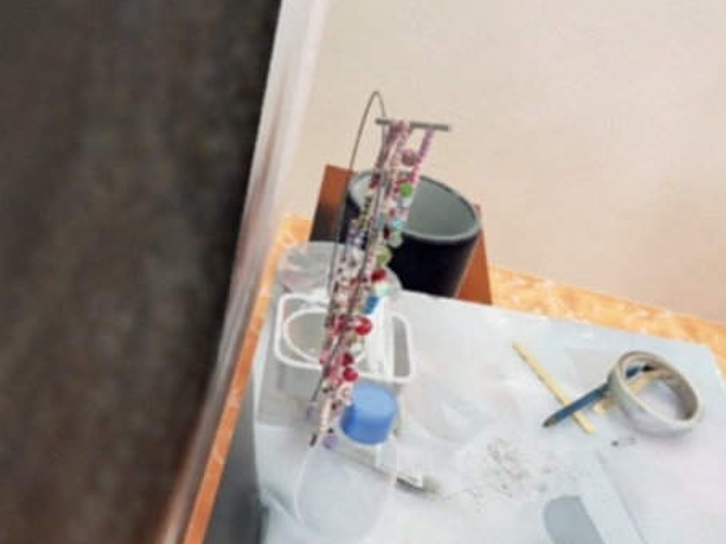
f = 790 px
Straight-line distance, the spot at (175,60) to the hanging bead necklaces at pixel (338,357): 16.9 centimetres.
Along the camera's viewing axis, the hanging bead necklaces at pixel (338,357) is 34.3 centimetres out.
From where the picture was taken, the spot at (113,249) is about 36.1 centimetres away.
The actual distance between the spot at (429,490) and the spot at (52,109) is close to 35.0 centimetres.
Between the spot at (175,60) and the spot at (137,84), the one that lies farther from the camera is the spot at (175,60).
